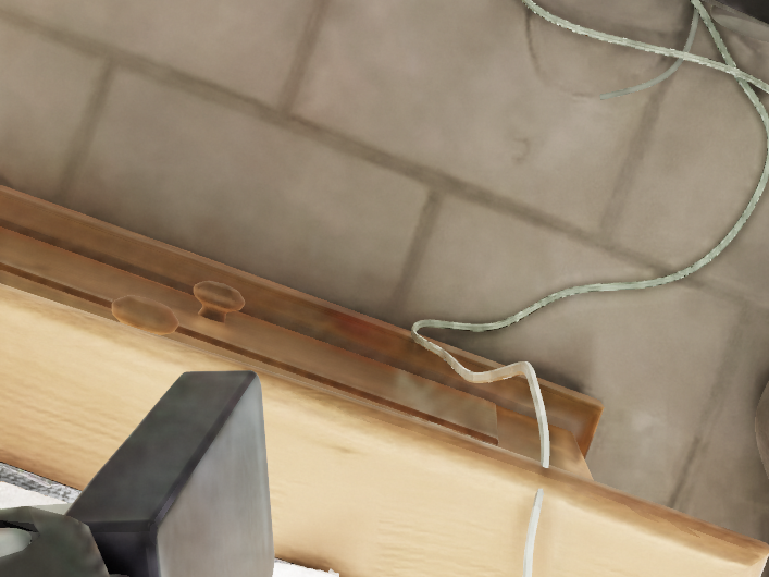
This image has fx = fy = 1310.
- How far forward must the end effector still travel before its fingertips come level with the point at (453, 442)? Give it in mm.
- about 406 mm
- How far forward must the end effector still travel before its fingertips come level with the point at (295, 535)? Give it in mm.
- about 389 mm
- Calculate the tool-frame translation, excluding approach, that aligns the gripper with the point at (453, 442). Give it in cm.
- left by 4.8 cm; down by 14.9 cm
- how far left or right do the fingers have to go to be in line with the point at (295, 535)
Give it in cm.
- left by 11.5 cm
